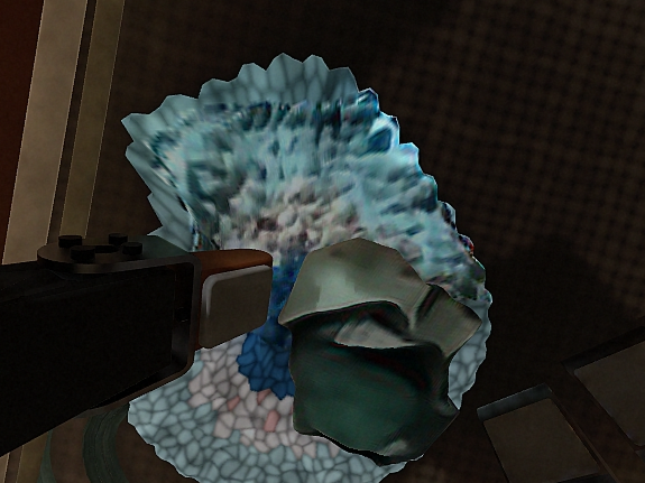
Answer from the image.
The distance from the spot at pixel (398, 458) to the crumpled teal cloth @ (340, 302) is 0.08 m.
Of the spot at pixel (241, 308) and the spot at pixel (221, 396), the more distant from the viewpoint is the spot at pixel (221, 396).
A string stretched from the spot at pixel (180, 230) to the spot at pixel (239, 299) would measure 0.07 m.
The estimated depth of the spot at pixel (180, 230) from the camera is 0.13 m.
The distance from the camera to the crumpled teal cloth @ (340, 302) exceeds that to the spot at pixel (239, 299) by 0.03 m.
